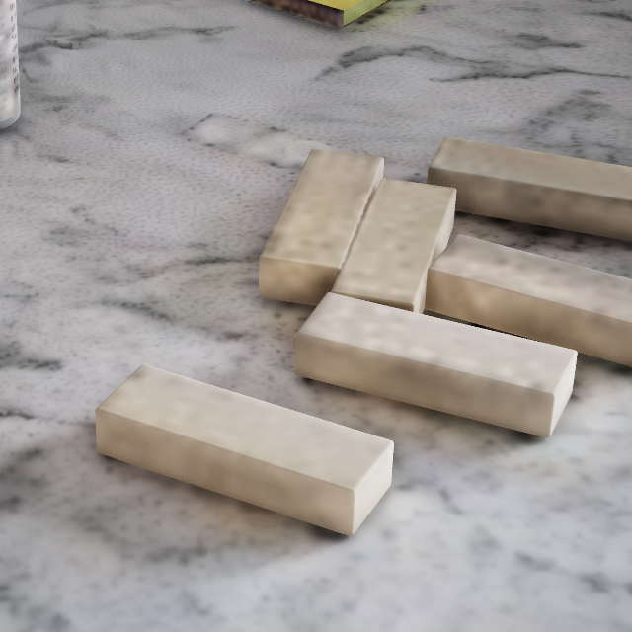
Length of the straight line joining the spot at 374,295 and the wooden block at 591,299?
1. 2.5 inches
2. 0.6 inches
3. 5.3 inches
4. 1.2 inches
1.
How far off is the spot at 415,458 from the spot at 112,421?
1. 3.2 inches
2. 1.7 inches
1.
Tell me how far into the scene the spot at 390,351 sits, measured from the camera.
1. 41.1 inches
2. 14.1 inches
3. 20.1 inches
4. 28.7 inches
3.
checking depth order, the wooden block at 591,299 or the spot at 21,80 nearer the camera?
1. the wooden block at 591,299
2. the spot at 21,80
1.
